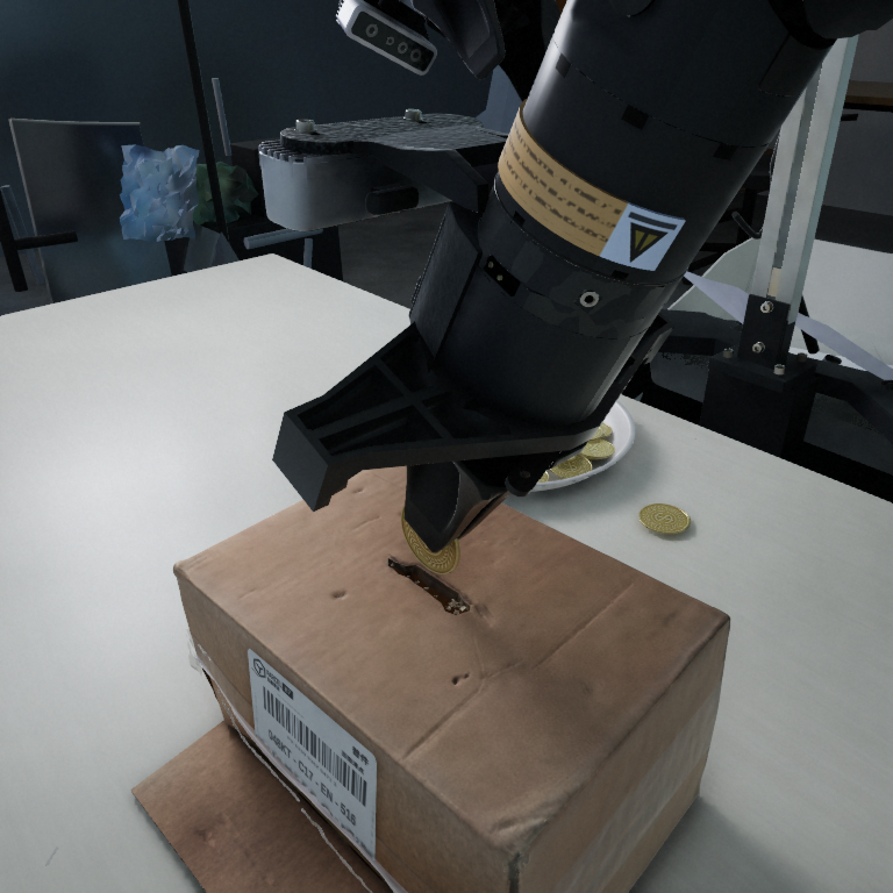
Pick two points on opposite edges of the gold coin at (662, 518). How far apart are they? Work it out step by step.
Real size ≈ 3.5 cm
Opposite edges: (639, 518), (689, 518)
Size in pixels = 689 − 639 = 50 px
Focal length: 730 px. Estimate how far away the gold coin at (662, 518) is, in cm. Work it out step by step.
Depth = focal length × real size ÷ size in pixels = 730 × 3.5 ÷ 50 = 51.1 cm
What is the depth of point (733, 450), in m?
0.601
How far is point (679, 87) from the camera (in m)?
0.148
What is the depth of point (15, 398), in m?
0.710
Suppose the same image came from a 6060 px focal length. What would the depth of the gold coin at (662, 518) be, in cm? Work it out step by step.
Depth = focal length × real size ÷ size in pixels = 6060 × 3.5 ÷ 50 = 424.2 cm
